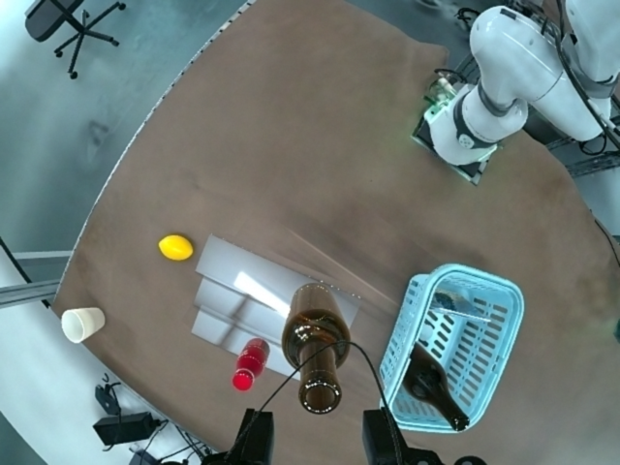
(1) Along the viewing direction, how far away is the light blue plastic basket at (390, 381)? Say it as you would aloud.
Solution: Four hundred seventy-seven millimetres.
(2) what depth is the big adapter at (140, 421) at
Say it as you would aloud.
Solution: Five hundred eighty-six millimetres.
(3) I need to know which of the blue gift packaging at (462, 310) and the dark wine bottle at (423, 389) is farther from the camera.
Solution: The blue gift packaging.
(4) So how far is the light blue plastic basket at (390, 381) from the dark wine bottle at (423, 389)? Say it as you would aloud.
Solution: Sixty-four millimetres.
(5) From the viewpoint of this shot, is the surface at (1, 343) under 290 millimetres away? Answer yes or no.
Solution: No.
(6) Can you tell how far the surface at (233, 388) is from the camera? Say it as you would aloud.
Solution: Six hundred forty-four millimetres.
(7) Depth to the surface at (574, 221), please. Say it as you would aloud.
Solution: Six hundred fifty-two millimetres.
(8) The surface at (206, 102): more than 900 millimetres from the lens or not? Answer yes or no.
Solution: No.
